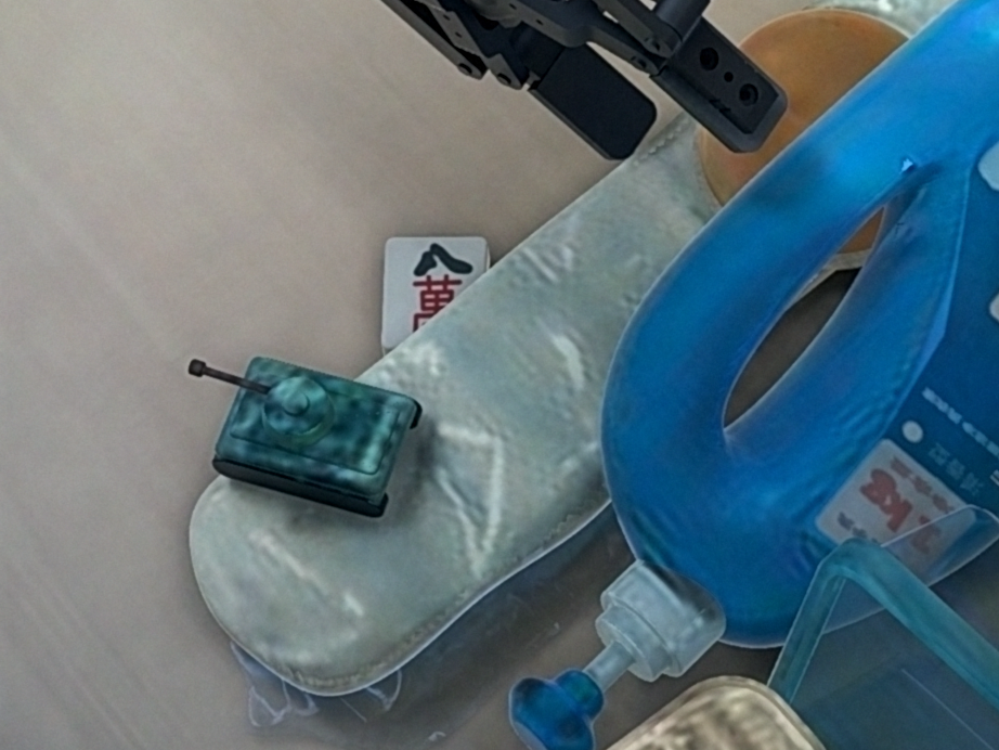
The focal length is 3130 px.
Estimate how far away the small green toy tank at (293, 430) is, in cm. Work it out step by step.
Real size: about 3.9 cm
Edge pixels: (277, 491), (311, 369)
Size in pixels = sqrt((311 - 277)^2 + (491 - 369)^2) = 127 px
Distance = focal length * real size / size in pixels = 3130 * 3.9 / 127 = 96.1 cm
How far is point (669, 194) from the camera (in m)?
1.027
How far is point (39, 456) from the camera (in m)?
1.005
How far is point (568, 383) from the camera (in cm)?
98.3
